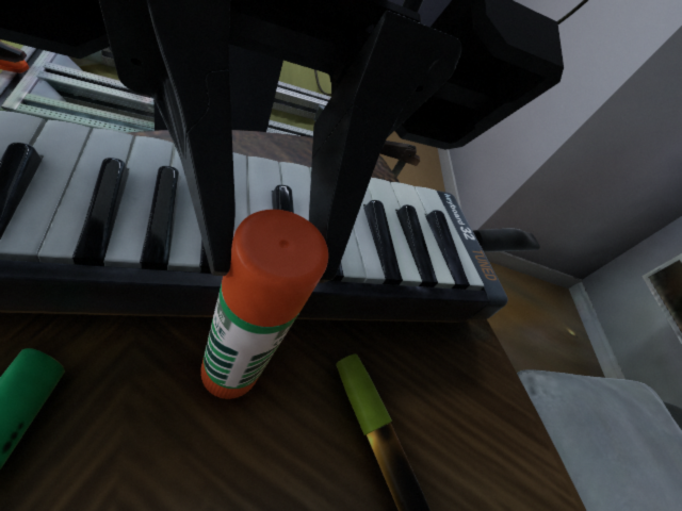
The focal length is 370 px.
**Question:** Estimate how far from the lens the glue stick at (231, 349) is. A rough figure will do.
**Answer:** Its depth is about 12 cm.

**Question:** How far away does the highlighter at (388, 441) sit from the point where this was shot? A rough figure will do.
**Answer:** 16 cm from the camera.

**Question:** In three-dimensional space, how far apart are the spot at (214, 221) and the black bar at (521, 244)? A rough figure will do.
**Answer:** They're about 24 cm apart.

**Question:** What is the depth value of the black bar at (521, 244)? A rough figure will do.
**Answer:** Depth: 27 cm.

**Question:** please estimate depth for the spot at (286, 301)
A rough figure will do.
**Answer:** That's 9 cm.

